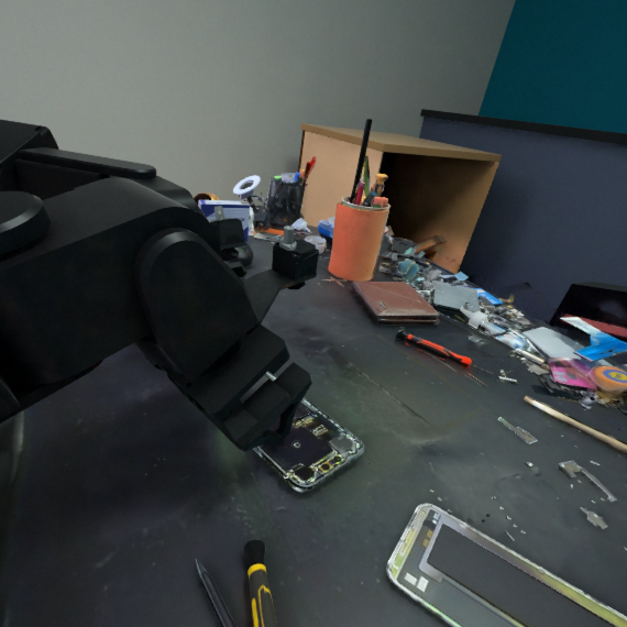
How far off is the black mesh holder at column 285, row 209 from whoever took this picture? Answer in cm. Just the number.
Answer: 91.0
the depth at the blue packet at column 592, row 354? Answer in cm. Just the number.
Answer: 51.5
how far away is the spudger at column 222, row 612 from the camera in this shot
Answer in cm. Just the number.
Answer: 20.4
